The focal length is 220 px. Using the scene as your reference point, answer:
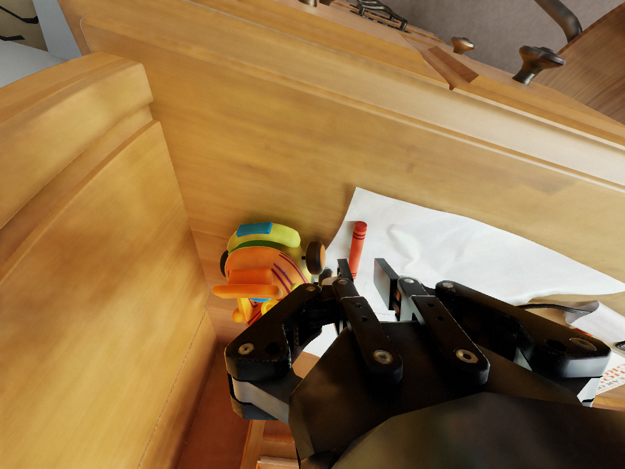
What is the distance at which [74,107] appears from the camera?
78 mm

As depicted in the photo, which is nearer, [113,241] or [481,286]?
[113,241]

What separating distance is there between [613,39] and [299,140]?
56.2cm

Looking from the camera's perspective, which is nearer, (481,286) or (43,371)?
(43,371)

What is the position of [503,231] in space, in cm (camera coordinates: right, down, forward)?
(13.5, -0.2, 15.4)

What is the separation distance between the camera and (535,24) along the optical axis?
576 mm

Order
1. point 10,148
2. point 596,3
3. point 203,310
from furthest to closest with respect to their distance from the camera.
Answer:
point 596,3
point 203,310
point 10,148

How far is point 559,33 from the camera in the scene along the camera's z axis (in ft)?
1.913

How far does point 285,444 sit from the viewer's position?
0.284 meters

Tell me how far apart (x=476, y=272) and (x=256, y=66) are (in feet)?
0.750

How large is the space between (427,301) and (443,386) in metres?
0.037

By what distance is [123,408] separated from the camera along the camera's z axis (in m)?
0.155

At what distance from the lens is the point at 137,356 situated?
15.7cm

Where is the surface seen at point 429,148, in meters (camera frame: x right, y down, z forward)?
(0.064, -0.047, 0.120)

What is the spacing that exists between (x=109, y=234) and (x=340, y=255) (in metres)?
0.157

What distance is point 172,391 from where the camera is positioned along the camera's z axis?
0.241 m

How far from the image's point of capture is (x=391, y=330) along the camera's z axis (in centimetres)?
8.8
